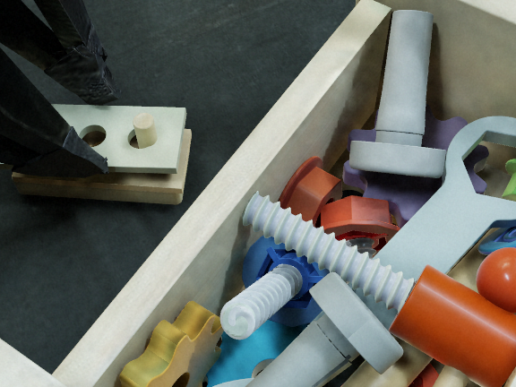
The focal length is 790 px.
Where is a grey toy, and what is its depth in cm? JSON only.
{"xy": [393, 110], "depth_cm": 26.6}
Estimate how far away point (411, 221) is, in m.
0.263
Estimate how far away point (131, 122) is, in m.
0.317
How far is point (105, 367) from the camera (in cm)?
21.5
